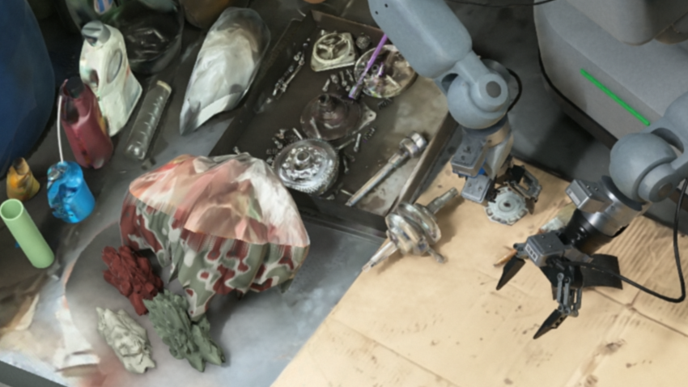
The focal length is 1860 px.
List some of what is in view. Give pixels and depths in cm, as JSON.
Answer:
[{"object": "small amber bottle", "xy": [21, 179], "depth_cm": 330.8}, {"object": "clear measuring container", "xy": [159, 88], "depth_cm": 340.8}, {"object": "steel crankshaft", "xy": [414, 229], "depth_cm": 306.2}, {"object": "green tube", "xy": [39, 256], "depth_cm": 324.8}]

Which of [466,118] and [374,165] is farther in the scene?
[374,165]

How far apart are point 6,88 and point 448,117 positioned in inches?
30.72

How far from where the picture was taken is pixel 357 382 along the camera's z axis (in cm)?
300.3

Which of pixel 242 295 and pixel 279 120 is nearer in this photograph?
pixel 242 295

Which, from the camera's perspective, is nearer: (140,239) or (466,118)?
(466,118)

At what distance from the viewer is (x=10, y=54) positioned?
3.261 m

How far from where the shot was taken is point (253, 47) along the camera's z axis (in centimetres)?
330.9

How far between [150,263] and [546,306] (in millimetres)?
701

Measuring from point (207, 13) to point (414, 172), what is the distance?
567mm

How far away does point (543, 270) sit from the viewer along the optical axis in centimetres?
271.0

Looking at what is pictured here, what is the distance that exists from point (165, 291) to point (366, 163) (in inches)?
16.60

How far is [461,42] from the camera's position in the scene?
2856mm

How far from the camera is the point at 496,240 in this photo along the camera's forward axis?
3.107 meters

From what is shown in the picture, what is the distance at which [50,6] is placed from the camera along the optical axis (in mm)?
3607

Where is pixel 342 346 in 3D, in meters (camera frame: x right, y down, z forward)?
(-0.002, 0.250, 3.049)

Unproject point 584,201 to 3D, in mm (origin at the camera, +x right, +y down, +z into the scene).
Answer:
(335, 11, 2589)

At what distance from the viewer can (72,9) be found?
3456 millimetres
